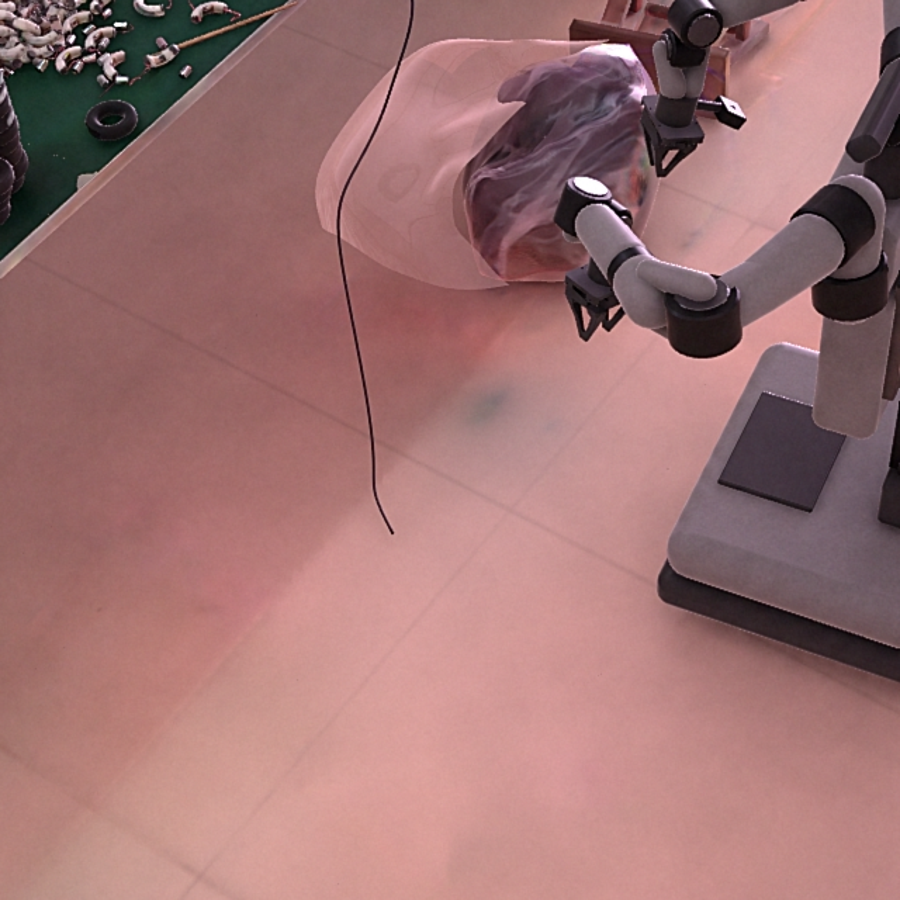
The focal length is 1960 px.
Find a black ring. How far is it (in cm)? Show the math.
Location: (110, 110)
Edges: (86, 120), (137, 120)
Size in the image = 137 - 86 = 51 px
Real size ≈ 7.1 cm
Depth = focal length × real size / size in the image = 1960 × 7.1 / 51 = 272.9 cm
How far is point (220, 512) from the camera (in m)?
3.241
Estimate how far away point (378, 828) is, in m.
2.839
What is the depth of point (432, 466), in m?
3.275
